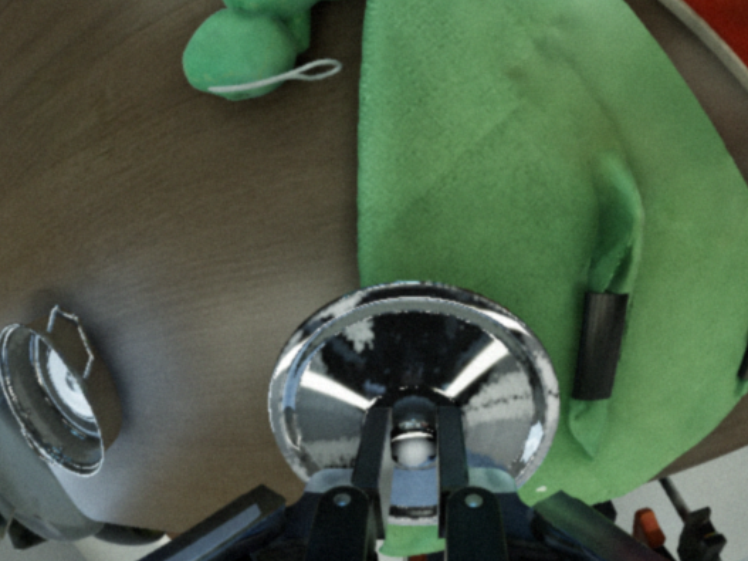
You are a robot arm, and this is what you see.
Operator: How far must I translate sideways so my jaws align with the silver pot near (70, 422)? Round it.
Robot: 24 centimeters left
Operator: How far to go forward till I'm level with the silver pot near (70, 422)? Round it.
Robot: roughly 4 centimeters
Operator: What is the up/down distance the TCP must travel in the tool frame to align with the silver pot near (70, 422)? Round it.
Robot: 5 centimeters down
